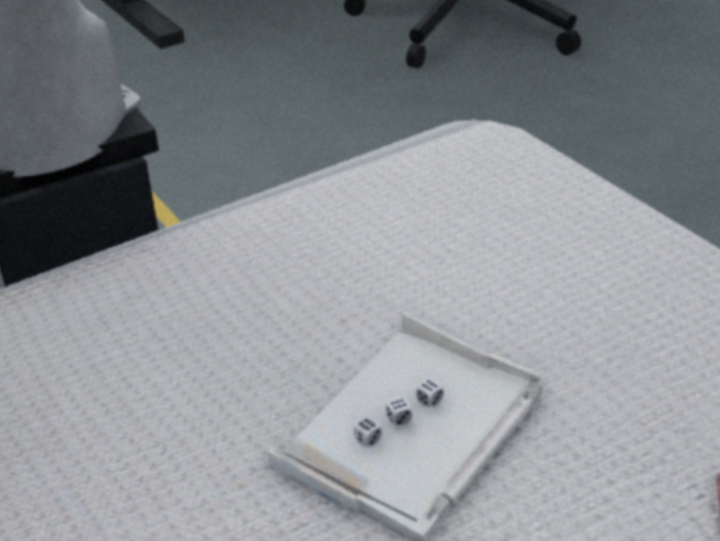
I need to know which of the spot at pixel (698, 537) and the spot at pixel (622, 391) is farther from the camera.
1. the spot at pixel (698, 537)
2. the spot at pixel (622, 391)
2

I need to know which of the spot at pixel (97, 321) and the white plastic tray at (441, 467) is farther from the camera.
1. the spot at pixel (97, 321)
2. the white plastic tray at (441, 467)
1

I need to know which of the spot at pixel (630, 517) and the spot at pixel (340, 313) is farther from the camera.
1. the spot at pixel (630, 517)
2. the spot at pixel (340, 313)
2

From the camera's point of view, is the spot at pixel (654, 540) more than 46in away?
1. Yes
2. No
2

